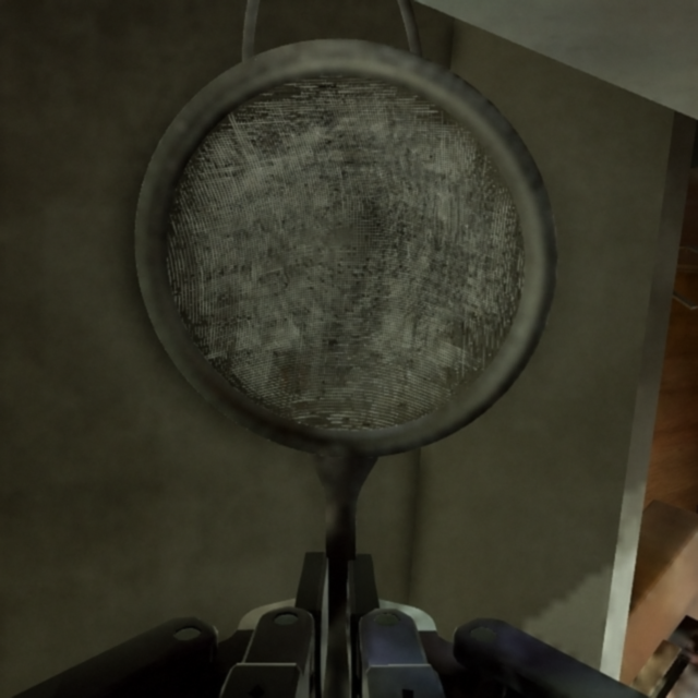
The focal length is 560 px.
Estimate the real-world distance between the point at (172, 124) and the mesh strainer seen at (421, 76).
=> 5.4 centimetres.
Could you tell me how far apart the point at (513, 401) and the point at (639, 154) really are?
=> 8.1 centimetres.
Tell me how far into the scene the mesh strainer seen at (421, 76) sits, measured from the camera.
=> 11.2 centimetres.
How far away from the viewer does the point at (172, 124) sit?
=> 12.2 centimetres.
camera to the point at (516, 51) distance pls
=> 17.9 centimetres.
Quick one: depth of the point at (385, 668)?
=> 9.3 centimetres.
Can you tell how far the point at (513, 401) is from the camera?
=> 18.5 centimetres.
